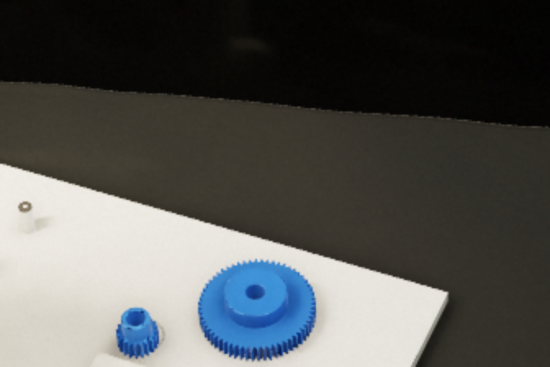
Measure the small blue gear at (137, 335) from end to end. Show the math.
True span ~ 2.7 cm
Edges: (137, 306), (137, 356)
Apparent span = 356 - 306 = 50 px
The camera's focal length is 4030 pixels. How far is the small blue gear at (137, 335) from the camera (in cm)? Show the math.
Depth = focal length * true span / apparent span = 4030 * 2.7 / 50 = 217.6 cm
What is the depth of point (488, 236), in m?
2.17
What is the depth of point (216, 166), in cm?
222.7
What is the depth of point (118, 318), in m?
2.15
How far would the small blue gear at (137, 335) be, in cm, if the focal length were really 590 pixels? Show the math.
Depth = focal length * true span / apparent span = 590 * 2.7 / 50 = 31.9 cm
